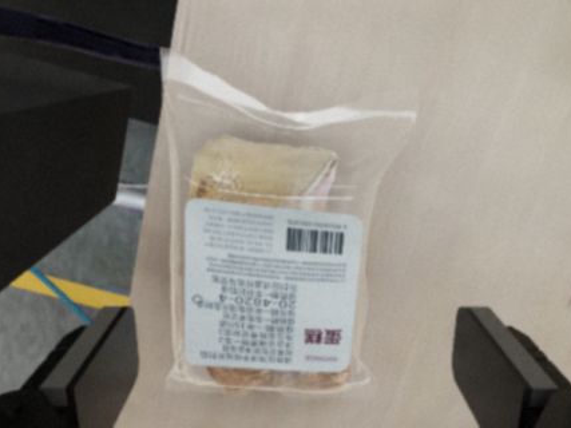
- How far away does the spot at pixel (115, 349) sit from the point where this was shot?
(1) 11.6 centimeters
(2) 7.2 centimeters
- 1
- depth of the spot at pixel (218, 285)
(1) 18.7 centimeters
(2) 8.5 centimeters
(3) 41.1 centimeters
- 1
- What's the spatial distance between the bread @ (241, 293) and the spot at pixel (115, 349)?
(1) 12.2 centimeters
(2) 7.5 centimeters
(3) 4.6 centimeters
(4) 19.9 centimeters
- 2
- Depth to the spot at pixel (56, 423), please.
(1) 13.6 centimeters
(2) 8.2 centimeters
(3) 22.3 centimeters
(4) 5.0 centimeters
- 2
- what depth is the bread @ (241, 293) at
(1) 11.7 centimeters
(2) 18.7 centimeters
- 2
